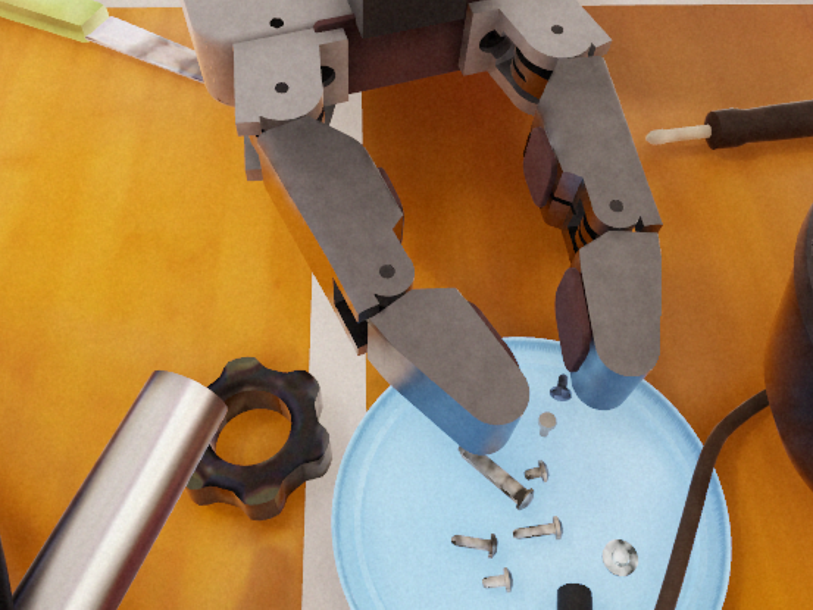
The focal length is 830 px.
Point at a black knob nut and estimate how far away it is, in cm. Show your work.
Position in the image: (290, 397)
Edges: (248, 517), (280, 371)
Apparent size = √((280 - 248)² + (517 - 371)²) = 149 px
True size ≈ 4.9 cm
Depth = focal length · true size / apparent size = 830 · 4.9 / 149 = 27.3 cm
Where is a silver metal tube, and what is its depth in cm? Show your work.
Position in the image: (171, 429)
Edges: (83, 481), (161, 530)
Apparent size = √((161 - 83)² + (530 - 481)²) = 92 px
True size ≈ 2.2 cm
Depth = focal length · true size / apparent size = 830 · 2.2 / 92 = 19.8 cm
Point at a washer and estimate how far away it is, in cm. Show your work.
Position in the image: (613, 559)
Edges: (619, 539), (619, 576)
Apparent size = 576 - 539 = 37 px
True size ≈ 1.1 cm
Depth = focal length · true size / apparent size = 830 · 1.1 / 37 = 24.7 cm
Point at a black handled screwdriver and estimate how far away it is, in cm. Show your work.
Position in the image: (716, 127)
Edges: (760, 107), (765, 142)
Apparent size = √((765 - 760)² + (142 - 107)²) = 35 px
True size ≈ 1.6 cm
Depth = focal length · true size / apparent size = 830 · 1.6 / 35 = 37.9 cm
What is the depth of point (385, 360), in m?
0.265
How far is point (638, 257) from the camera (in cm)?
27.6
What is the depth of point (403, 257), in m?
0.265
